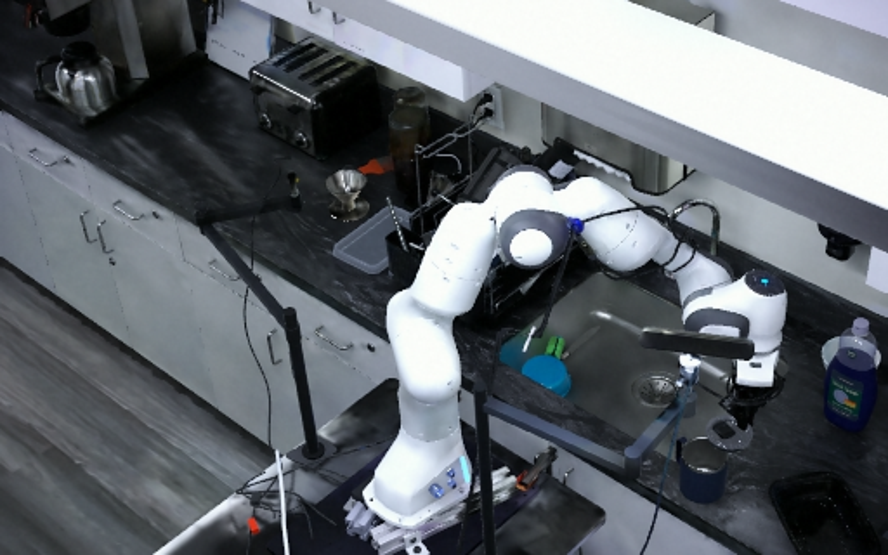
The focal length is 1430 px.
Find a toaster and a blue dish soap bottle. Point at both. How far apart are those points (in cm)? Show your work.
Toaster: pixel (313, 85), depth ~ 365.5 cm
Blue dish soap bottle: pixel (845, 391), depth ~ 281.9 cm
Offset in the image plane ~ 133.3 cm
Depth offset = 365.5 - 281.9 = 83.6 cm
Straight-line distance = sqrt(offset in the image plane**2 + depth offset**2) = sqrt(133.3**2 + 83.6**2) = 157.3 cm
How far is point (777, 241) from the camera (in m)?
3.086
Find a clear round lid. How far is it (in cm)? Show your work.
Position in the image: (724, 429)
Edge pixels: (706, 433), (752, 433)
Size in pixels = 752 - 706 = 46 px
True size ~ 8.7 cm
Distance = focal length * true size / size in pixels = 1430 * 8.7 / 46 = 270.5 cm
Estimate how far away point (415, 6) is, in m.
1.387
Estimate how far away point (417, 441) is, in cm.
266.0
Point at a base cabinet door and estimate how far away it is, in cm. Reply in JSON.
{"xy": [153, 285], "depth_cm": 400.1}
